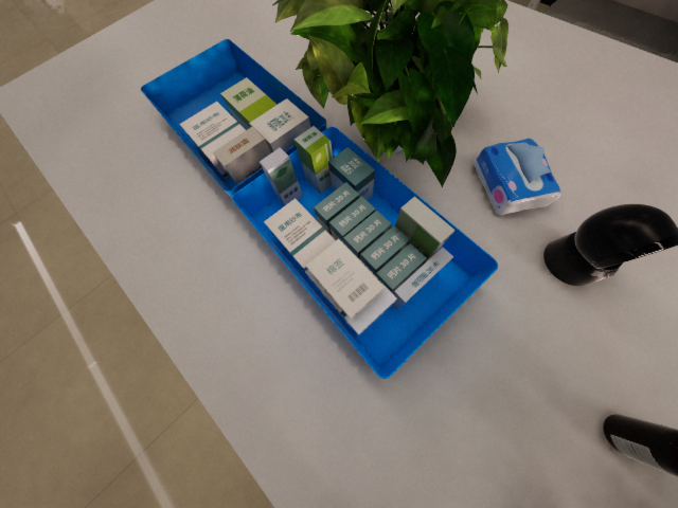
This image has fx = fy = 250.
- Compute the depth of the dark brown medicine bottle @ column 652, row 447 in camera coordinates. Measure in mm.
- 278 mm.
- Estimate the camera's range to the green medicine box @ column 316, row 173. Measure in mm.
- 437 mm.
- Please estimate how far the black rounded gadget @ column 583, row 252 lies from the teal medicine box @ column 364, row 238. Measure in mm.
- 310 mm.
- Along the viewing direction, how far away is the potted plant @ column 427, row 76 (mm)?
- 315 mm.
- Who's closer to the camera, the spot at column 85, row 214 or the black rounded gadget @ column 583, row 252?
- The black rounded gadget @ column 583, row 252.
